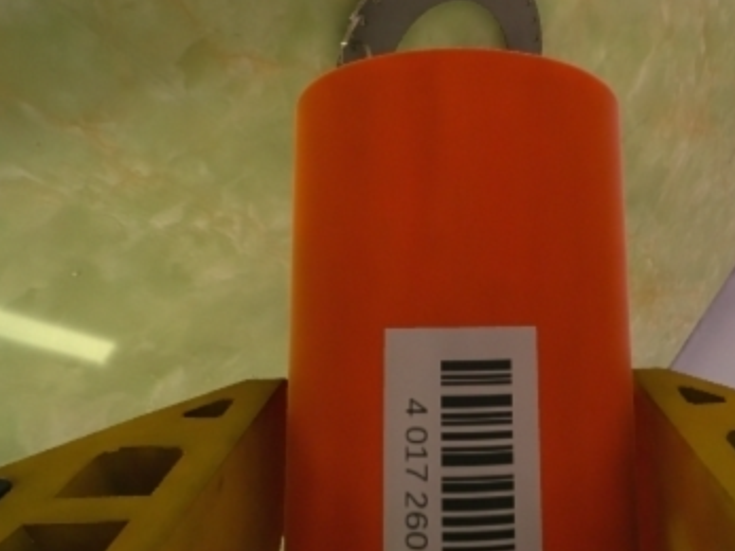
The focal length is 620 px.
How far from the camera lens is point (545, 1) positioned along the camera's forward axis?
33.1 centimetres

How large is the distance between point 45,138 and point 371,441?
21.1 centimetres

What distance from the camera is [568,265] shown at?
7.0cm

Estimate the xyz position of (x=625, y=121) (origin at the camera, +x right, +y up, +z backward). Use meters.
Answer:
(0.191, 0.113, -0.428)

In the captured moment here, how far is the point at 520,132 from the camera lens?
2.73 inches

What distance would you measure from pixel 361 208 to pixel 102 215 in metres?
0.213

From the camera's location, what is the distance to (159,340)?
11.94 inches

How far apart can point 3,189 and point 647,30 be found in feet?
1.237

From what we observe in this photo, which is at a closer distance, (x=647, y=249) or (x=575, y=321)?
(x=575, y=321)

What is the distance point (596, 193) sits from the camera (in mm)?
73

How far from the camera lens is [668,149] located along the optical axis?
48.0 cm

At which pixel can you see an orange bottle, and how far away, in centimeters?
[492, 422], 6.7 centimeters

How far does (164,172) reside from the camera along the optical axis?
0.872 feet

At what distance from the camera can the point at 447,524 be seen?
0.220 ft

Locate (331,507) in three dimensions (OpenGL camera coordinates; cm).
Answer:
(-0.3, -2.6, -7.4)

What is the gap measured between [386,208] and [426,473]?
0.095 feet

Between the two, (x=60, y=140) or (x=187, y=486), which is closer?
(x=187, y=486)

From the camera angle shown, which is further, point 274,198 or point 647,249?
point 647,249
